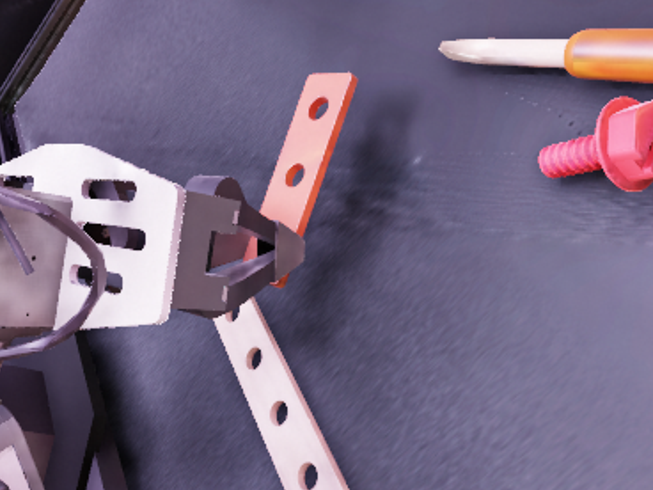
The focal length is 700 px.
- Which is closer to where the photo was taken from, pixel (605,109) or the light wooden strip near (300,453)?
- Pixel (605,109).
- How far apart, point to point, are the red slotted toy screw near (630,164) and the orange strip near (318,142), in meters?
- Approximately 0.142 m.
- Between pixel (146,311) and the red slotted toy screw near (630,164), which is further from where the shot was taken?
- The red slotted toy screw near (630,164).
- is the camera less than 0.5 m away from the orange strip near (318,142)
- Yes.
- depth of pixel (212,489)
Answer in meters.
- Approximately 0.368 m.
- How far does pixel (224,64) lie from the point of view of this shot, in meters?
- Approximately 0.489 m.
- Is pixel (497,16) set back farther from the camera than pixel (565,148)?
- Yes.
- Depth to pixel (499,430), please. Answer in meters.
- Approximately 0.275 m.
